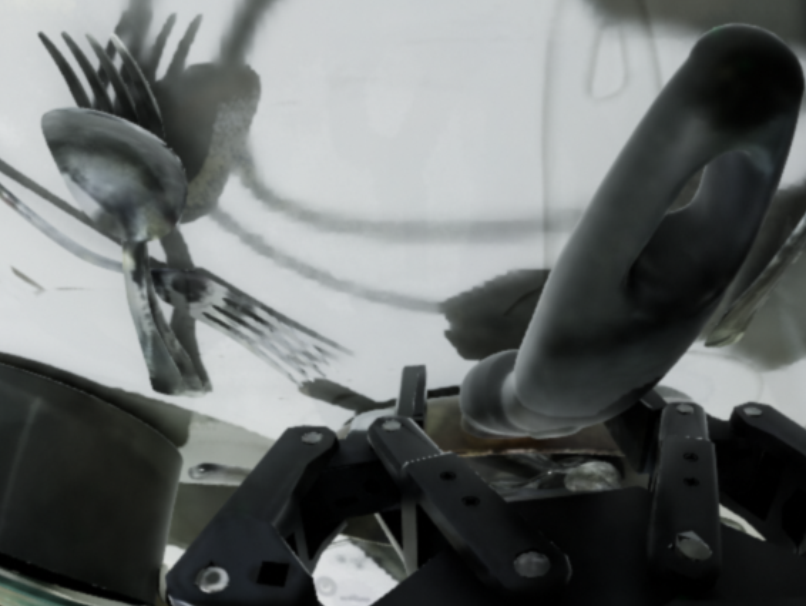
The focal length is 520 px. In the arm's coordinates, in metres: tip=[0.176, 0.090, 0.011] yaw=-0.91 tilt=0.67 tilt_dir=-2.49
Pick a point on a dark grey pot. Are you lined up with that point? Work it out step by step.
Dark grey pot: at (43, 461)
Going straight down, the gripper lands at: (510, 354)
Offset right in the image ~ -0.210 m
Offset up in the image ~ -0.049 m
Image right, in the arm's axes = (cos(yaw), sin(yaw)) = (cos(-0.91), sin(-0.91)) = (0.614, -0.790)
Image up, in the arm's axes = (-sin(yaw), cos(yaw)) = (0.790, 0.614)
Move = offset right * image right + offset up * image up = -0.210 * (0.614, -0.790) + (-0.049) * (0.790, 0.614) = (-0.168, 0.136) m
Goal = tip + move = (0.176, 0.090) + (-0.168, 0.136) = (0.008, 0.226) m
Distance to move = sqrt((-0.168)**2 + 0.136**2) = 0.216 m
Lined up (within 0.02 m)? 0.216 >= 0.02, so no
